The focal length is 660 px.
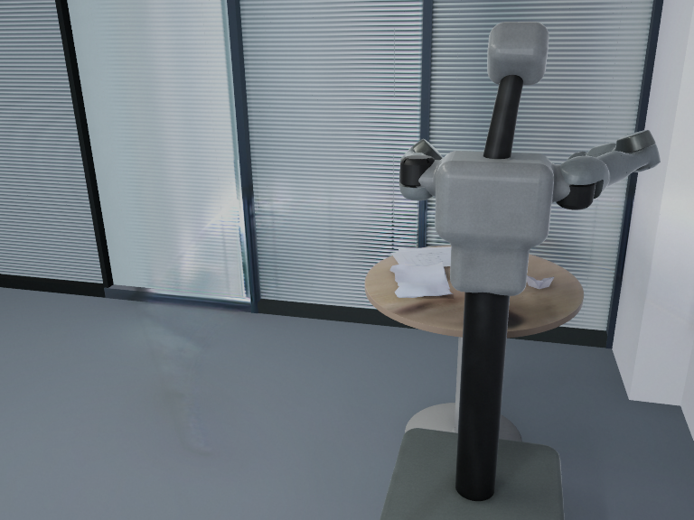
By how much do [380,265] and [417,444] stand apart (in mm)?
745

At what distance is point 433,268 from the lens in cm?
265.8

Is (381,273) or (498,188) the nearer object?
(498,188)

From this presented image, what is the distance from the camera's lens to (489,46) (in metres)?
1.68

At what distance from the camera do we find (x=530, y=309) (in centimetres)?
233.7

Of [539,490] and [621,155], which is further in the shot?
[539,490]

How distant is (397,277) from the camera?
259.5 centimetres

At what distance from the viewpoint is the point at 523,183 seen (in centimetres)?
168.9

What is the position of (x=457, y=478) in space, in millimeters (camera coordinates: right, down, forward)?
(364, 717, 2153)

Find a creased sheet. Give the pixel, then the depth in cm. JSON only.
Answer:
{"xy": [416, 278], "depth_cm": 260.6}

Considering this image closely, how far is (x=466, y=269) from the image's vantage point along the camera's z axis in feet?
6.03

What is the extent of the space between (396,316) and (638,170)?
91.3 centimetres

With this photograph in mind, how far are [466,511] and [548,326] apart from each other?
665 millimetres

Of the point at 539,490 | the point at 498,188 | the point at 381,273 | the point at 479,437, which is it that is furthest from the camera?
the point at 381,273

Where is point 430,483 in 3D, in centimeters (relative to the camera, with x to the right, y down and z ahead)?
(28.2, 75.4, 221.2)

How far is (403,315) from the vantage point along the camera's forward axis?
90.93 inches

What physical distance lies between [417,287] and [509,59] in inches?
40.95

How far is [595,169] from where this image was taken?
171.5cm
